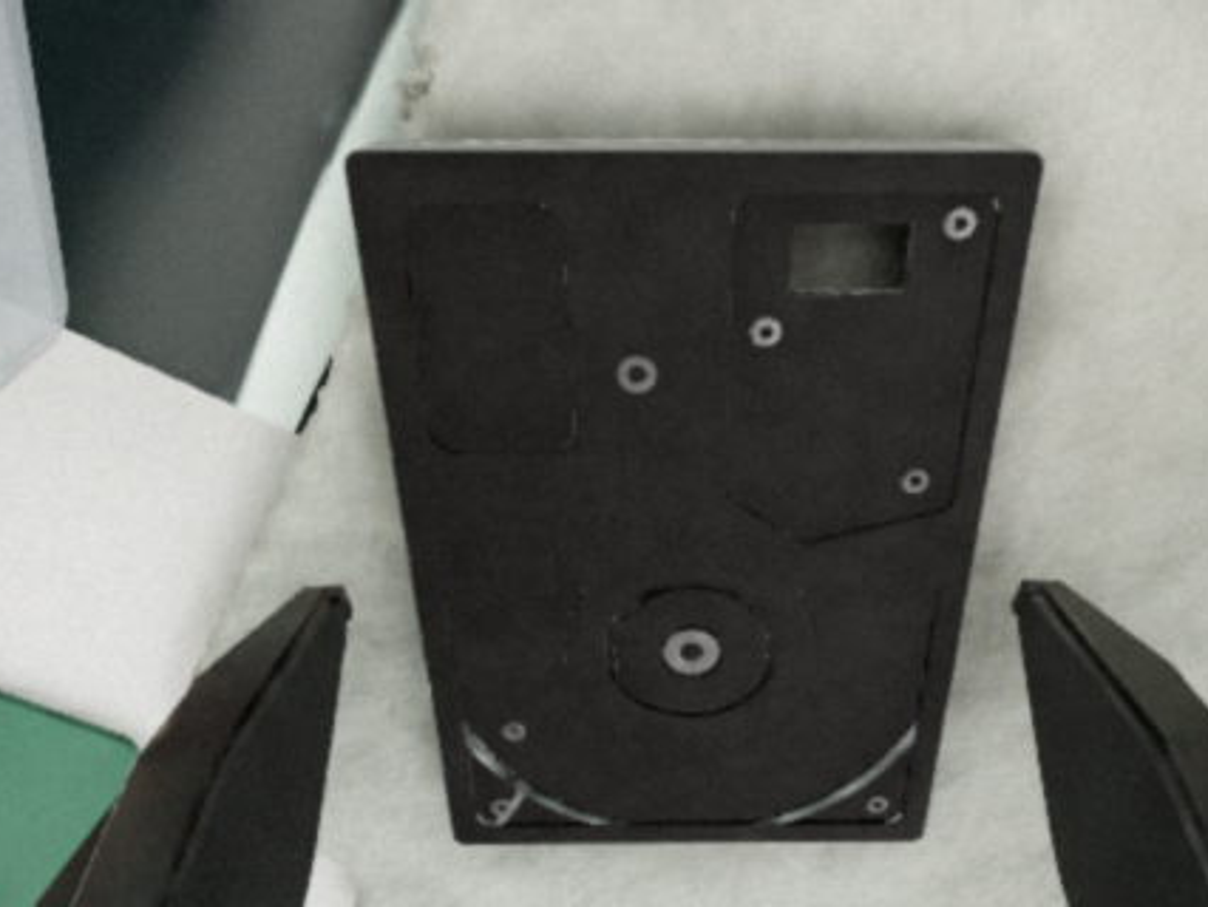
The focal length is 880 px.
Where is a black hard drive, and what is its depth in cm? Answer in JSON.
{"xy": [687, 667], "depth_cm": 11.6}
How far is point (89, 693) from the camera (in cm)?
14.0
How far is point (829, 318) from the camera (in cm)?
9.5
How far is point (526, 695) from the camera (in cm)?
11.9
